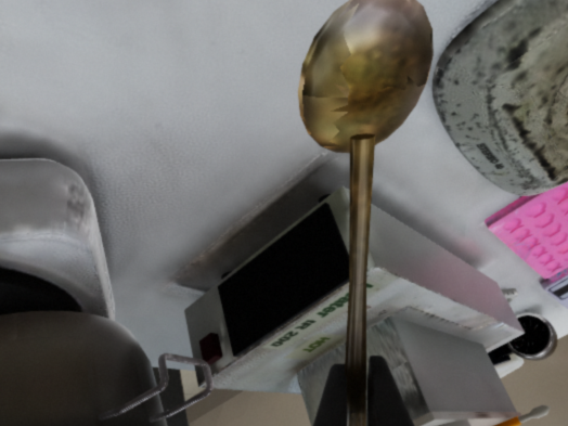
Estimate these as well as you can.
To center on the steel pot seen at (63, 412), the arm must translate left.
